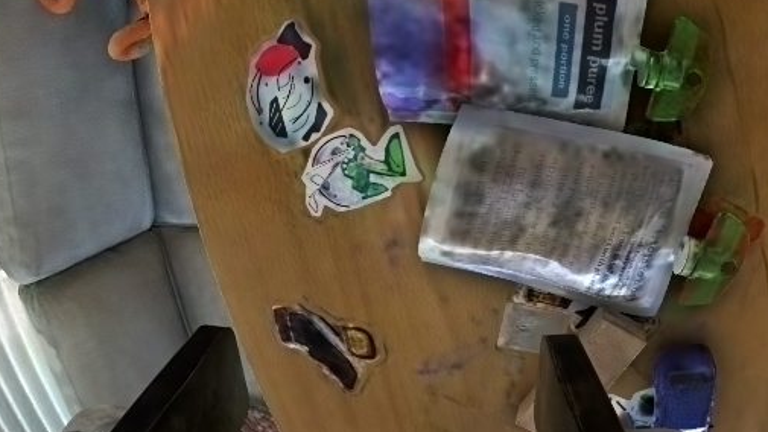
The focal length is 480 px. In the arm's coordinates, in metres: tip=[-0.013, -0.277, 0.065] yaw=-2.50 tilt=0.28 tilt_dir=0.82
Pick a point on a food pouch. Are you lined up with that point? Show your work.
Food pouch: at (587, 219)
Where the gripper would land: (477, 217)
Gap right in the image ≈ 0.041 m
Gap up in the image ≈ 0.000 m
Image right, in the arm's axes = (cos(yaw), sin(yaw)) = (cos(-2.50), sin(-2.50)) = (-0.801, -0.598)
Image up, in the arm's axes = (-sin(yaw), cos(yaw)) = (0.598, -0.801)
Move = gap right × image right + gap up × image up = 0.041 × (-0.801, -0.598) + 0.000 × (0.598, -0.801) = (-0.033, -0.025) m
Goal = tip + move = (-0.013, -0.277) + (-0.033, -0.025) = (-0.046, -0.302) m
Distance to move = √((-0.033)² + (-0.025)²) = 0.041 m
Lined up (within 0.02 m)? 0.041 ≥ 0.02, so no
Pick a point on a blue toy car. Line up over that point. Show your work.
Blue toy car: at (689, 365)
Where the gripper would land: (477, 217)
Gap right in the image ≈ 0.098 m
Gap up in the image ≈ -0.064 m
Image right, in the arm's axes = (cos(yaw), sin(yaw)) = (cos(-2.50), sin(-2.50)) = (-0.801, -0.598)
Image up, in the arm's axes = (-sin(yaw), cos(yaw)) = (0.598, -0.801)
Move = gap right × image right + gap up × image up = 0.098 × (-0.801, -0.598) + (-0.064) × (0.598, -0.801) = (-0.117, -0.007) m
Goal = tip + move = (-0.013, -0.277) + (-0.117, -0.007) = (-0.130, -0.284) m
Distance to move = √((-0.117)² + (-0.007)²) = 0.117 m
Lined up already (within 0.02 m)? 0.117 ≥ 0.02, so no
